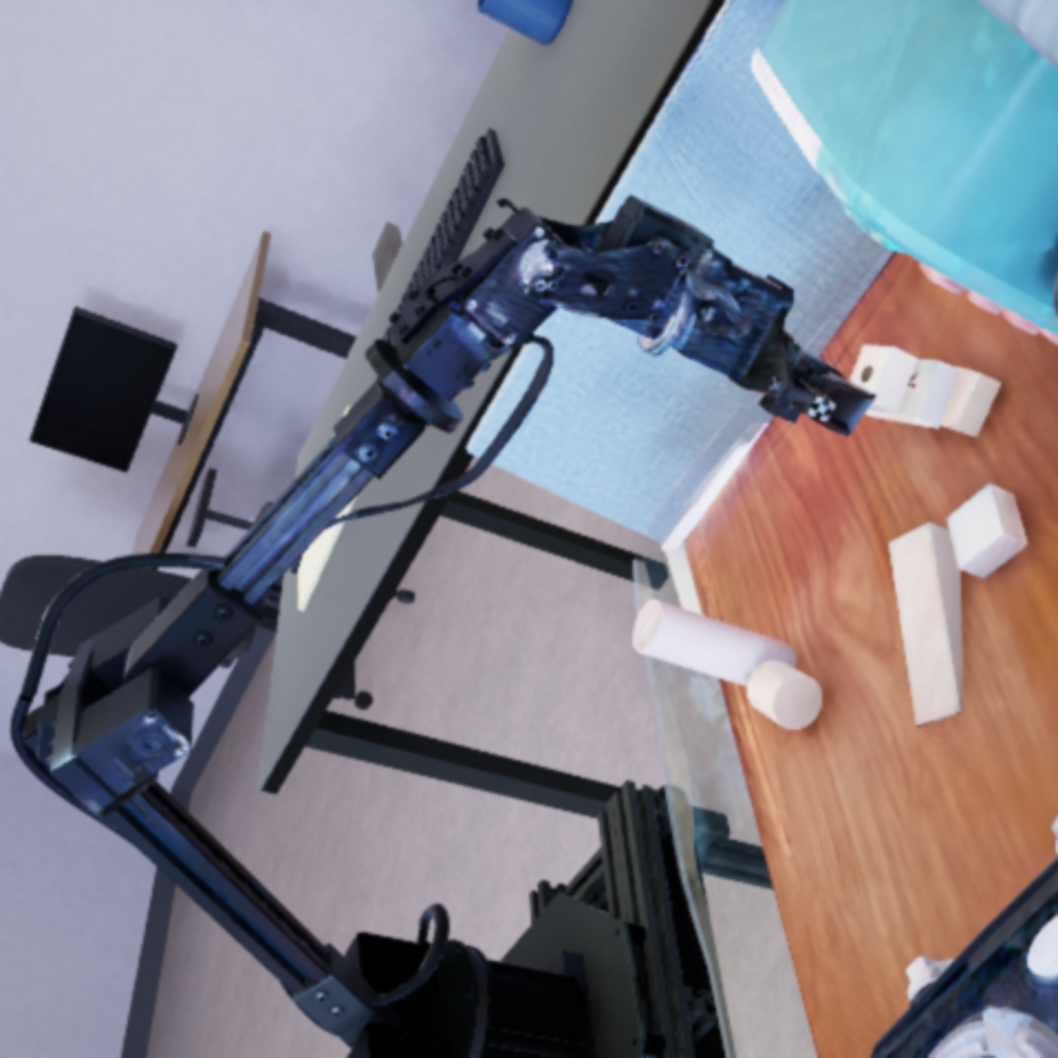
(1) the white square block @ [981, 547] how wide
I need it in cm. Answer in a sentence.
Solution: The width of the white square block @ [981, 547] is 3.6 centimeters.
(2) I need the actual distance from the white rectangular block @ [922, 406] to the tall cylinder @ [728, 653], not the on-screen one. I need it in cm. Answer in a sentence.
Solution: The 3D distance between the white rectangular block @ [922, 406] and the tall cylinder @ [728, 653] comes to 16.7 centimeters.
(3) Could you tell me how far apart the white square block @ [981, 547] and the long wooden wedge block @ [933, 624] really are? I need it in cm. Answer in a sentence.
Solution: A string stretched from the white square block @ [981, 547] to the long wooden wedge block @ [933, 624] would measure 4.5 centimeters.
(4) Between the tall cylinder @ [728, 653] and the white square block @ [981, 547], which is nearer the lens? Answer in a sentence.
Solution: Looking at the white square block @ [981, 547] and the tall cylinder @ [728, 653], the camera sits closer to the white square block.
